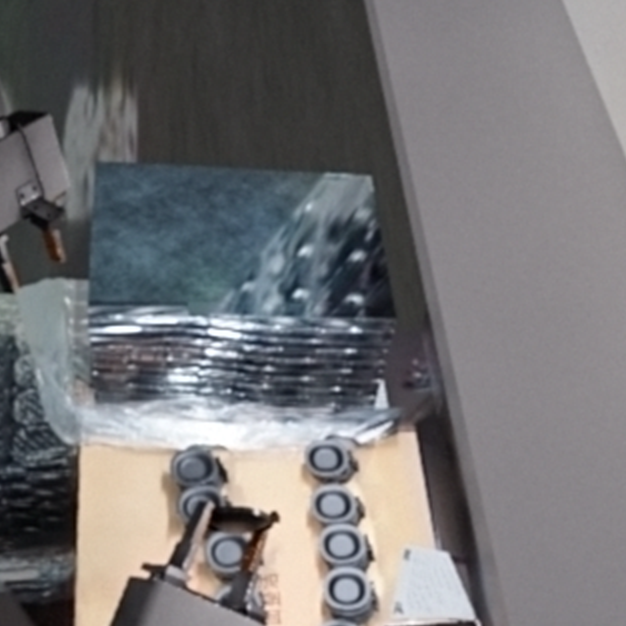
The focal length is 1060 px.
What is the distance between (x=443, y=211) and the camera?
93.0 centimetres

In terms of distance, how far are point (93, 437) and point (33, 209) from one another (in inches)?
18.11

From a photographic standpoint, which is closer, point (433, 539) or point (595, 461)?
point (595, 461)

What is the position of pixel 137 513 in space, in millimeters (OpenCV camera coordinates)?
(-231, 268, 1447)

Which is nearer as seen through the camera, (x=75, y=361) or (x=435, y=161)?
(x=435, y=161)

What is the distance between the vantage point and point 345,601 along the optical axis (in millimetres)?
1348

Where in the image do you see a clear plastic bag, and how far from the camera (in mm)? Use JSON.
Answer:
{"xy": [165, 425], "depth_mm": 1520}

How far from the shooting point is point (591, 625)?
666 mm

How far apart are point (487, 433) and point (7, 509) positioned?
1.181 meters

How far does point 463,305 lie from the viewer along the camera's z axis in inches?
33.63

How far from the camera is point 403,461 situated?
1.546m

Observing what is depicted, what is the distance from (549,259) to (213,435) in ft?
2.414

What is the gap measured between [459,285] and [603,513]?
0.767 ft

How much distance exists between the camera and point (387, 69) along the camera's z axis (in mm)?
1072

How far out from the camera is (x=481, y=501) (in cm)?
72.9

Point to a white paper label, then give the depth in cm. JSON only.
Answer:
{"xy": [433, 585], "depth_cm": 140.8}

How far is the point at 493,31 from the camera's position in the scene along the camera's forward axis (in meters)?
1.136

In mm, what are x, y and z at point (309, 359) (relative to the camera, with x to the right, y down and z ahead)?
(-3, 64, 1469)

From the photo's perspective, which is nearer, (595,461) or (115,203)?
(595,461)
